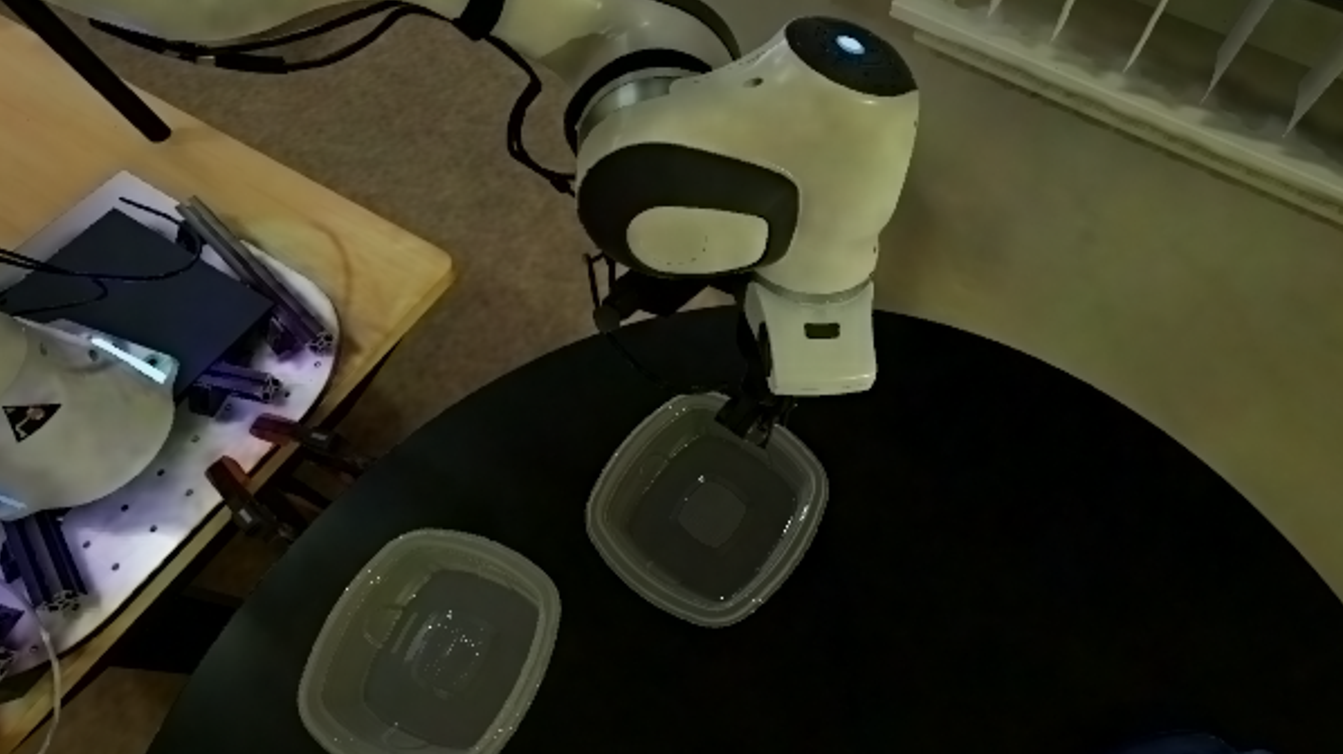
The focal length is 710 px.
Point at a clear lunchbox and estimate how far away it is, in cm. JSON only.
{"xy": [432, 694], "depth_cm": 58.2}
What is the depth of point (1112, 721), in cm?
58.1
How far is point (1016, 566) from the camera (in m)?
0.638
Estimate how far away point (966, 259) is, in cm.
111.6
